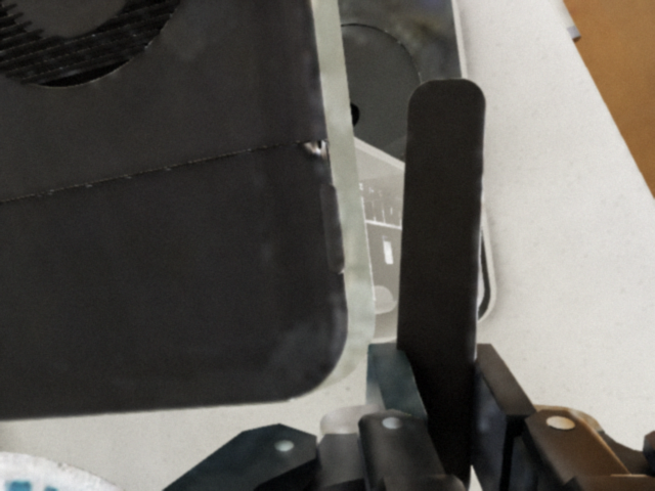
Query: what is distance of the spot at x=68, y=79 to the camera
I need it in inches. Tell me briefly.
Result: Depth: 10.6 in.
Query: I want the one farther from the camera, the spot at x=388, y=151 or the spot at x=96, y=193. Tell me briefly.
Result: Looks like the spot at x=388, y=151.
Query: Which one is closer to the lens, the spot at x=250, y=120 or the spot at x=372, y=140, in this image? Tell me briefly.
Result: the spot at x=250, y=120
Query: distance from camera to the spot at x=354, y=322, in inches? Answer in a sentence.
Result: The depth is 9.3 in.
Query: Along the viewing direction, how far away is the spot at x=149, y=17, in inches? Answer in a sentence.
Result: The depth is 10.1 in.
